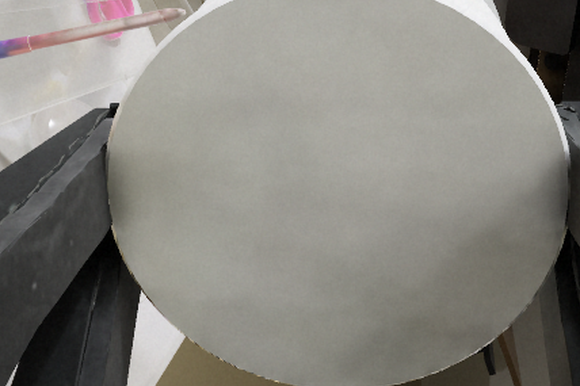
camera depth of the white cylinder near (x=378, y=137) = 78 millimetres
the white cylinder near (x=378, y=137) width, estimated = 47 millimetres
